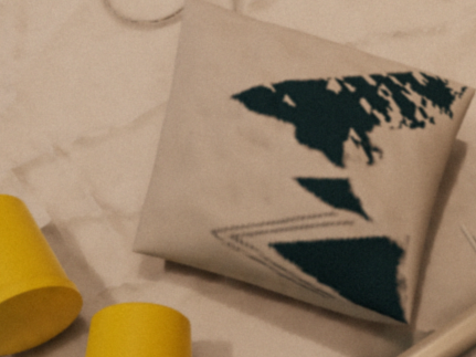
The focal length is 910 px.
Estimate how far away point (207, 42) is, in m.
1.058
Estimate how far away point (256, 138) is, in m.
0.971
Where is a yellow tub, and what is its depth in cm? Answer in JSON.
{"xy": [27, 285], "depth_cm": 93.5}
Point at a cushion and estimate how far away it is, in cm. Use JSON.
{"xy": [274, 130], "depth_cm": 96.6}
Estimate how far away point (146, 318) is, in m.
0.943
